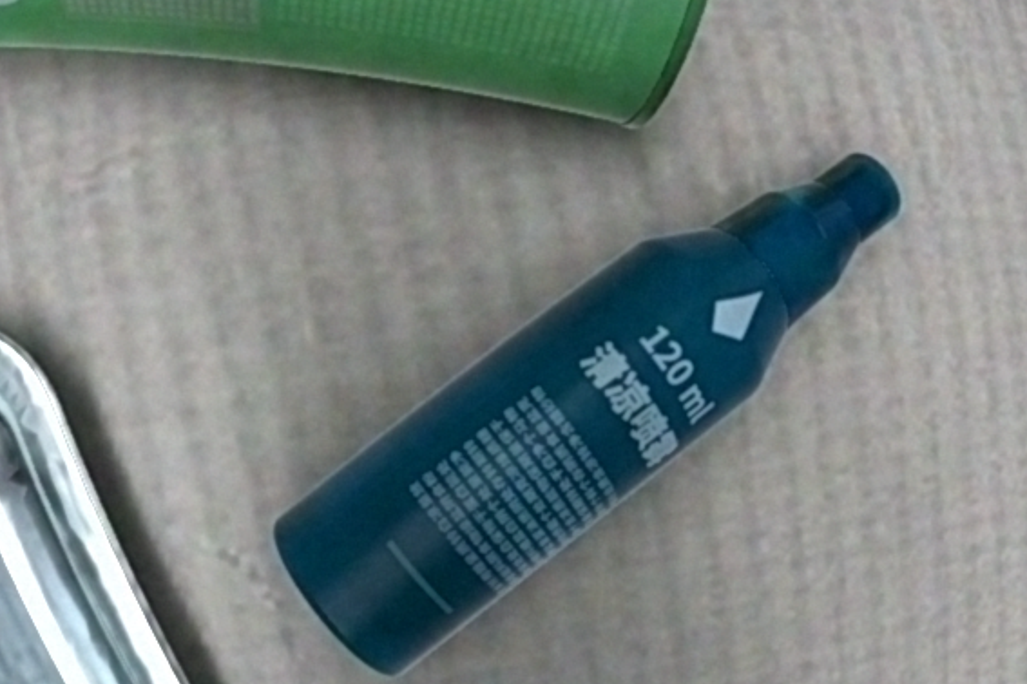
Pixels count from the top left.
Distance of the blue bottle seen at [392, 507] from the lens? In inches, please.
About 6.1 in.

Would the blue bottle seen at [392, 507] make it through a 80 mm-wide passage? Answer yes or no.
Yes.

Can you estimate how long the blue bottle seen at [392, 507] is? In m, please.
About 0.111 m.

